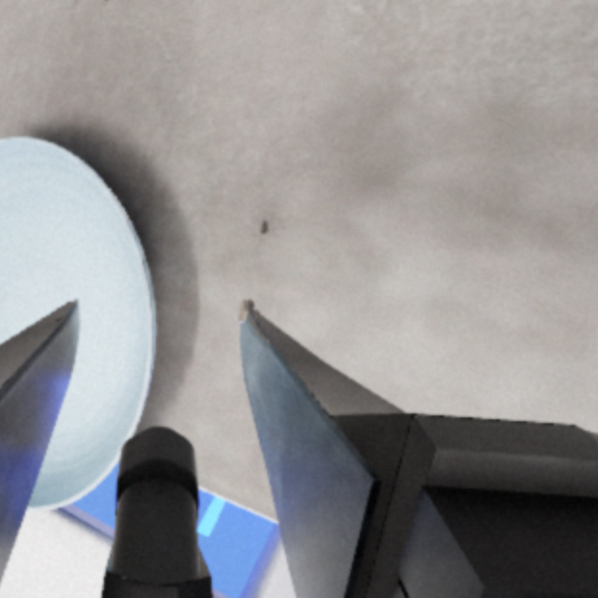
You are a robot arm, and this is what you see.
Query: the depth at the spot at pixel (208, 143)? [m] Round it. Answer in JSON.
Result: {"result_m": 0.20}
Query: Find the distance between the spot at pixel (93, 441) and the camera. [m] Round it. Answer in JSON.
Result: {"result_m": 0.23}
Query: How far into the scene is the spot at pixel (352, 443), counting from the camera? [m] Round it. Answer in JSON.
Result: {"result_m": 0.08}
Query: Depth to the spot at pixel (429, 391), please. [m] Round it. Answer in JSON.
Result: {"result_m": 0.20}
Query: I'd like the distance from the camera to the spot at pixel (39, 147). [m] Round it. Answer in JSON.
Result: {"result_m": 0.19}
